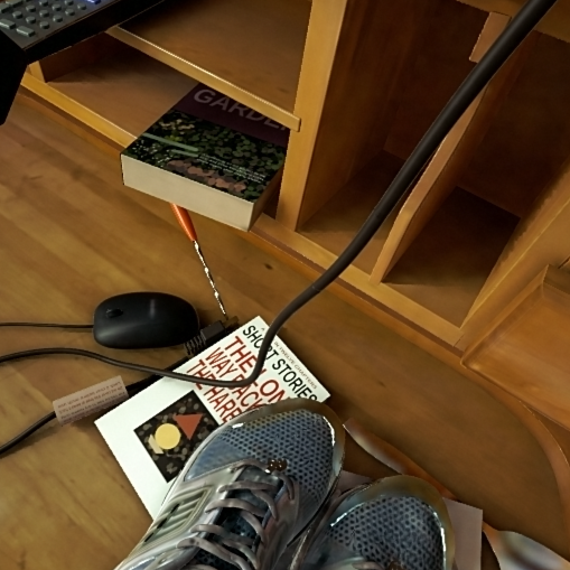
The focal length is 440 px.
how big is the black computer mouse at x=149, y=321 lengthwise
[inches] 4.0 inches.
how wide the black computer mouse at x=149, y=321 is in inches? 2.3 inches.
Depth reading at the black computer mouse at x=149, y=321 in inches? 16.3 inches.
